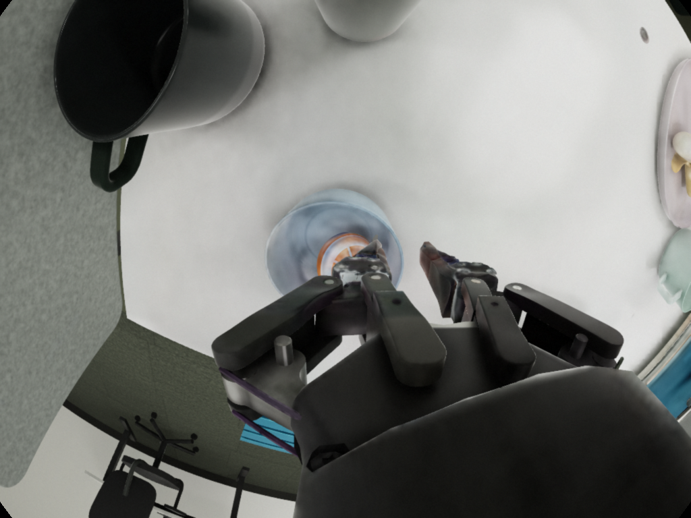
Operator: Can you measure the black mug seen at (117,70) to the spot at pixel (503,73)?
Robot: ~12.8 inches
Operator: Kindly provide the distance between the spot at pixel (136,344) and the spot at pixel (528,251).
Robot: ~69.2 inches
Operator: Determine whether the spot at pixel (503,73) or the black mug seen at (117,70) is closer to the camera.
Robot: the black mug seen at (117,70)
Operator: Estimate depth: the spot at pixel (249,429).
Robot: ~20.0 inches
Operator: please estimate depth for the spot at pixel (136,344)
Robot: ~50.4 inches
Operator: Is the spot at pixel (579,40) more remote from the camera than the spot at pixel (584,202)?
Robot: no
Operator: Tell me how far into the scene the spot at pixel (528,251) sits, measured from the camera.
Robot: ~11.1 inches
